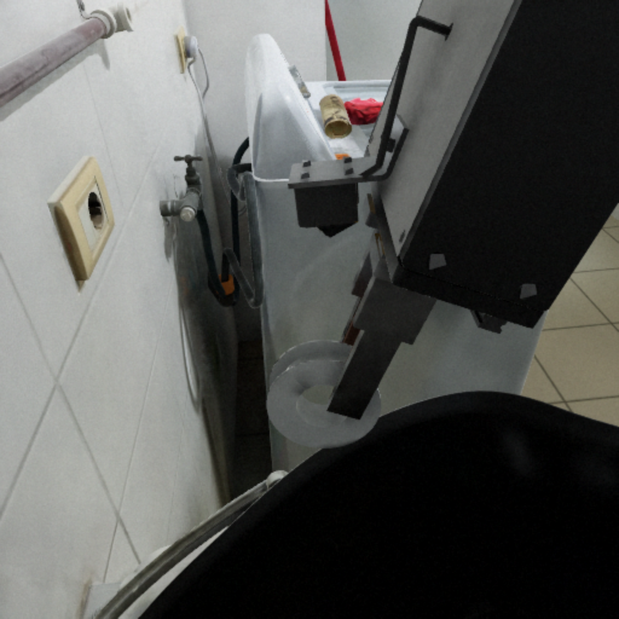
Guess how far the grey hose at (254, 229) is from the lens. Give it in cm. 86.2 cm
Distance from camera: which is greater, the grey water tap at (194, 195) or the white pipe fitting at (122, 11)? the grey water tap
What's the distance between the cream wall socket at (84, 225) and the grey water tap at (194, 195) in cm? 41.5 cm
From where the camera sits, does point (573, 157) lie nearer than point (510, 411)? yes
